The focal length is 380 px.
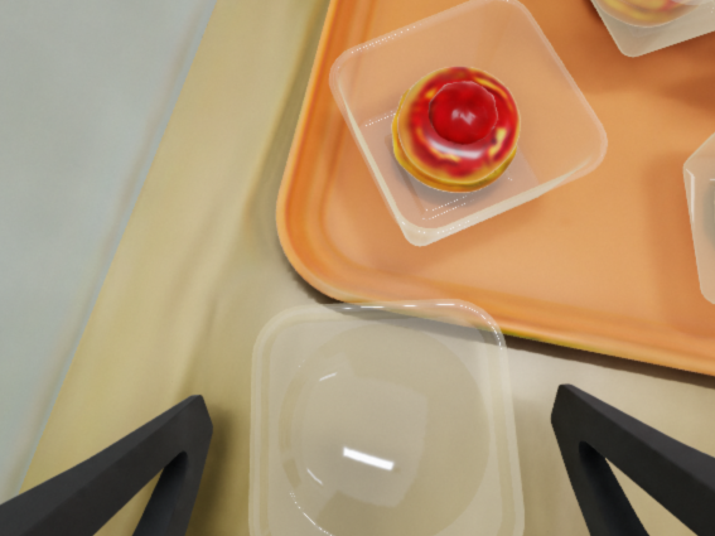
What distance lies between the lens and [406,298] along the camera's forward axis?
4.87 inches

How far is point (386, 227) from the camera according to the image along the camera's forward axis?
14.2 cm

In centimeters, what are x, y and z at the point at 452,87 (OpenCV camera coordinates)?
(3.1, -5.8, 12.7)

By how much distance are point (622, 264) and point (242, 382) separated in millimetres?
140

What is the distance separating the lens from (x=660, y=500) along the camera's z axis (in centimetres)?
6.4

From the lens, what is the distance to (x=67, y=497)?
6.1 centimetres

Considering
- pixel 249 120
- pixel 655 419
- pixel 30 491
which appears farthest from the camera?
pixel 249 120

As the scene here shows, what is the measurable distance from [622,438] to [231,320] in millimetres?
119

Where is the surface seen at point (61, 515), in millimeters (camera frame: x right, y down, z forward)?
(-47, 39, 59)

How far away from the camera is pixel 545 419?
0.401 ft

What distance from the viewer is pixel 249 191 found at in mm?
152

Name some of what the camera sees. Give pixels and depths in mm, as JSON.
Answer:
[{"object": "round red pastry", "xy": [479, 116], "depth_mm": 123}, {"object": "clear container lid", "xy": [391, 474], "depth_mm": 118}]

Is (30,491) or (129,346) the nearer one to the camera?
(30,491)

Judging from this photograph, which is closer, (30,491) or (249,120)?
(30,491)

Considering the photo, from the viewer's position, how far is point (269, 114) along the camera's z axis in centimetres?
16.0

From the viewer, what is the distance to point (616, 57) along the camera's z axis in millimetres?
156

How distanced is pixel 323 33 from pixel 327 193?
0.061 m

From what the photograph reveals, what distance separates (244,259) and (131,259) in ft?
0.140
